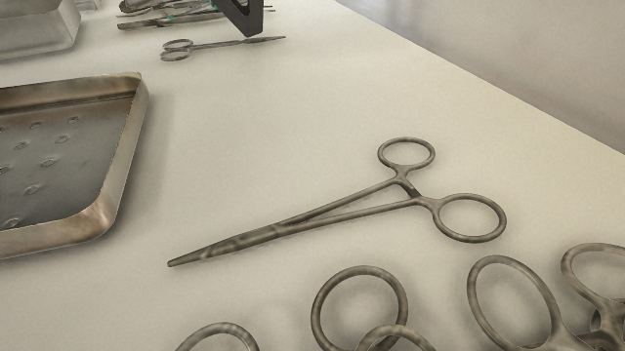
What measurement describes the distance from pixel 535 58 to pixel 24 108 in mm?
323

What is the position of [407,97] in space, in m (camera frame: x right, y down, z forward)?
(0.059, -0.048, 0.197)

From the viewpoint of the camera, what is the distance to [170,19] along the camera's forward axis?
0.312 meters

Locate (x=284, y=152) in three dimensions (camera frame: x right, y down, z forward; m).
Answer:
(-0.014, -0.011, 0.160)

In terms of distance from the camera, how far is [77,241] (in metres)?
0.117

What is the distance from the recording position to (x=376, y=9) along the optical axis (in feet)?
1.151

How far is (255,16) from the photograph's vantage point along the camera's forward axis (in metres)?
0.244

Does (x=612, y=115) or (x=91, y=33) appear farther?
(x=91, y=33)

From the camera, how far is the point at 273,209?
0.132 meters

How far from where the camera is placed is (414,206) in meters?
0.131

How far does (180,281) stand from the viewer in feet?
0.359

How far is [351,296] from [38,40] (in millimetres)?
322

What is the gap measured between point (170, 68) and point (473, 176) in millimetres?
220

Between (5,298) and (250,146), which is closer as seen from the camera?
(5,298)

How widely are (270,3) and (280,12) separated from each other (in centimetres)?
3.9

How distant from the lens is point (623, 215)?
12.3 centimetres

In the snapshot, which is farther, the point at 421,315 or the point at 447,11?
the point at 447,11
